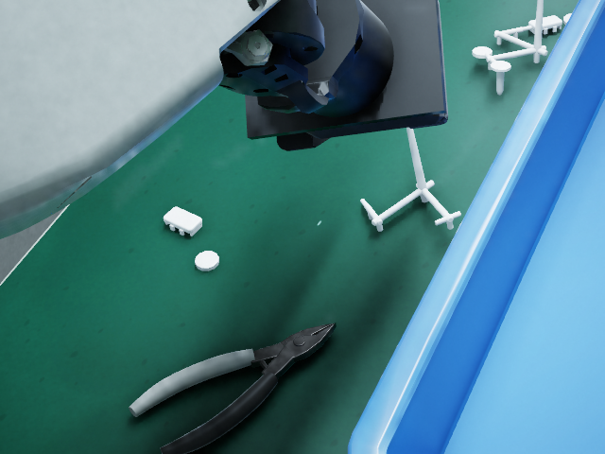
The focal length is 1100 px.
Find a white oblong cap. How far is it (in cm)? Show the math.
Pixel: (189, 219)
Endpoints: (166, 214), (198, 230)
Size in the image = sqrt((198 - 166)**2 + (230 - 214)**2) = 36 px
Actual size ~ 2.4 cm
Distance from the camera = focal length * actual size / size in the image = 1100 * 2.4 / 36 = 73.3 cm
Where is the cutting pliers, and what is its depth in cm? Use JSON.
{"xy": [201, 370], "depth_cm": 61.2}
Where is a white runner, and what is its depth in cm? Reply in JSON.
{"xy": [428, 197], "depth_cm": 69.3}
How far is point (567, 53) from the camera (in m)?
0.673
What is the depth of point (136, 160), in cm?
76.4
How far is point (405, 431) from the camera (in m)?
0.504
